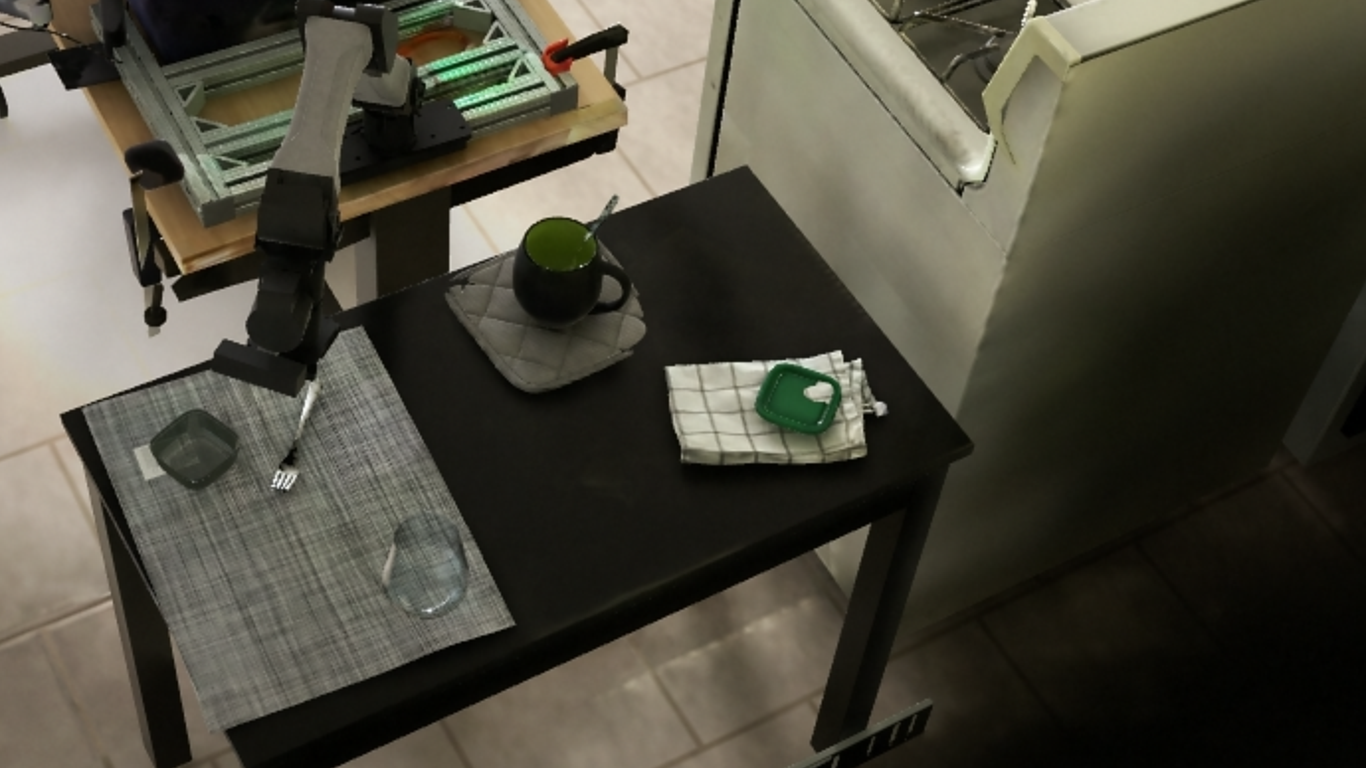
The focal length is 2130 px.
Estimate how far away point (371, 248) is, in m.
2.74
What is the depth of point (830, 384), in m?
2.46
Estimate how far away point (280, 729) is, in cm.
214.8
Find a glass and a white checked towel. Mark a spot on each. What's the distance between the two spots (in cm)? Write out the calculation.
Glass: at (418, 567), depth ~ 215.5 cm
White checked towel: at (727, 404), depth ~ 244.8 cm
Gap across the image ~ 35.7 cm
Depth gap = 244.8 - 215.5 = 29.3 cm
Straight-line distance = sqrt(gap across the image**2 + depth gap**2) = sqrt(35.7**2 + 29.3**2) = 46.2 cm
